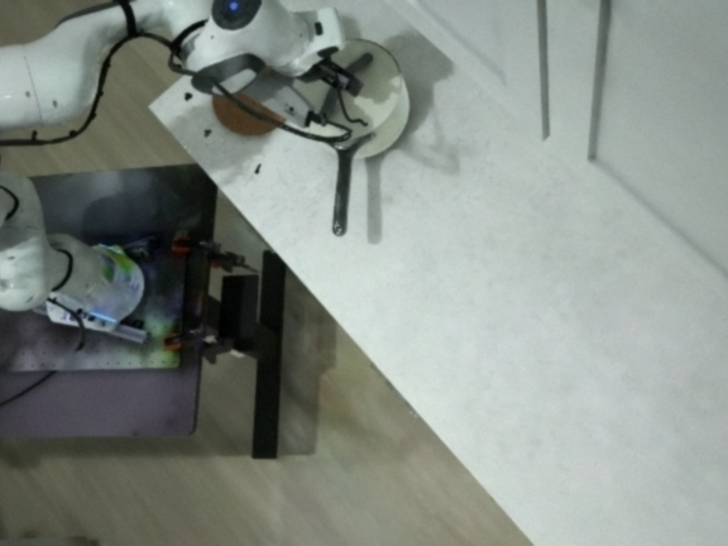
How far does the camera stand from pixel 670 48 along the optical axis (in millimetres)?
557

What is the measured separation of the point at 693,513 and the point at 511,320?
41.8 cm

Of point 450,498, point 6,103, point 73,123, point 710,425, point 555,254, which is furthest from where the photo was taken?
point 73,123

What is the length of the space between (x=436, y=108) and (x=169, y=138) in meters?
1.497

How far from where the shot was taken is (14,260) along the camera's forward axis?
4.492 feet

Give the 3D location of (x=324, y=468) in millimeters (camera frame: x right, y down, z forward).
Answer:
(-115, 567, 2356)

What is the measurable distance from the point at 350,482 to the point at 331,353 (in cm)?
38.3

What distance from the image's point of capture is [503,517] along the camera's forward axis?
2.205m

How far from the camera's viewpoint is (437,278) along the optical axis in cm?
144.4

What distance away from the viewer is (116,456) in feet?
8.242

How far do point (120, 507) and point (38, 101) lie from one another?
1.699m

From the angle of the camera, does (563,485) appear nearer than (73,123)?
Yes

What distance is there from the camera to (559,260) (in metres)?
1.403

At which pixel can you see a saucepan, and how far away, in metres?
(393, 130), 1.483 metres

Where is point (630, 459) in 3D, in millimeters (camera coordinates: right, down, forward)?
(427, 299, 1286)

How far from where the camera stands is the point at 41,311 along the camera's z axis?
1.776 m

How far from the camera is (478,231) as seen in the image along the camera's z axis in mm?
1451

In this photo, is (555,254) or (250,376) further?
(250,376)
